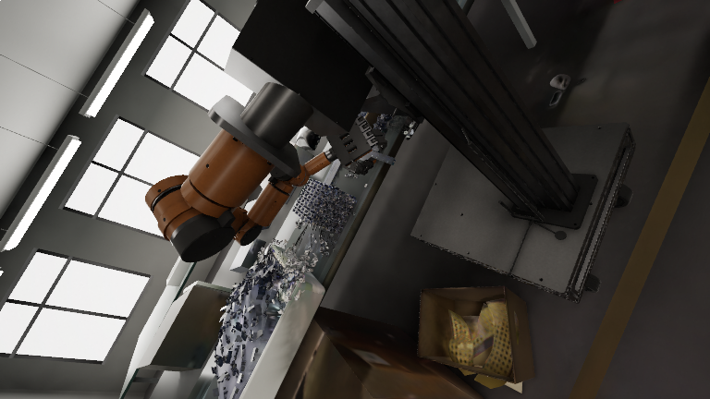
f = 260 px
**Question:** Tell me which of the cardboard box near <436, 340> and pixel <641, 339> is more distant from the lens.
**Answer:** cardboard box near <436, 340>

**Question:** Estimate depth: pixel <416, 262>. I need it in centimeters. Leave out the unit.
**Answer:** 161.6

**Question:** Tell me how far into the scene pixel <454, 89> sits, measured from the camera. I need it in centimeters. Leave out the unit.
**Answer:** 48.8

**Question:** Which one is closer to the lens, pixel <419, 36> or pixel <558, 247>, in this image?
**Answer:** pixel <419, 36>

